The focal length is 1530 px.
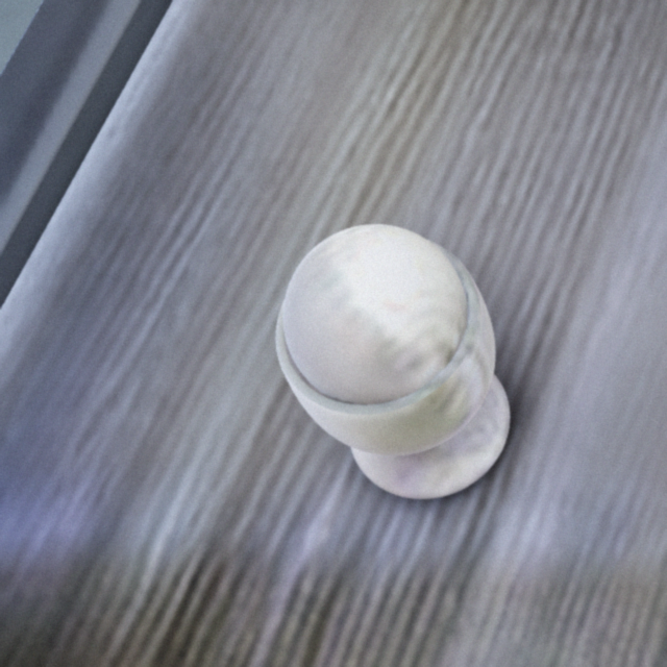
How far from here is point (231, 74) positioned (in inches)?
18.62

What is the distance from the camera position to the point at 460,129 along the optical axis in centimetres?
44.0

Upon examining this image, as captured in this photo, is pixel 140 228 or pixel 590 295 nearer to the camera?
pixel 590 295

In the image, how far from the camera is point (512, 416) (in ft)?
1.285

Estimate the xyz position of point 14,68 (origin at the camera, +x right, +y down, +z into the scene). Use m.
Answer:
(-0.101, -0.084, 0.483)

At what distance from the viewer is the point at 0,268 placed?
1.481ft

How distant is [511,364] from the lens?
1.309 ft

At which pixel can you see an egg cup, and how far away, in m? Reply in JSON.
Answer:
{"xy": [396, 452], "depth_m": 0.354}

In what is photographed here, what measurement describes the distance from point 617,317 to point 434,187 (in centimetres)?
6.9

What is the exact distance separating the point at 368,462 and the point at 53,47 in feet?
0.599

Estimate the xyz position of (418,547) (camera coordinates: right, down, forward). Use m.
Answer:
(0.021, 0.053, 0.381)

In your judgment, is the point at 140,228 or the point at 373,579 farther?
the point at 140,228

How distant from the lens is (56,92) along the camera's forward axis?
47.3 cm

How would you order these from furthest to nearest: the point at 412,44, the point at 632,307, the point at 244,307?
the point at 412,44 > the point at 244,307 > the point at 632,307

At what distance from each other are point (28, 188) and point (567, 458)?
0.603ft

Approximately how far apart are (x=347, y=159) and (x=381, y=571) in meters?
0.128

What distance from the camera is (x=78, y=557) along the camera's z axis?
0.405m

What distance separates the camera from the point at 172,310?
0.436 meters
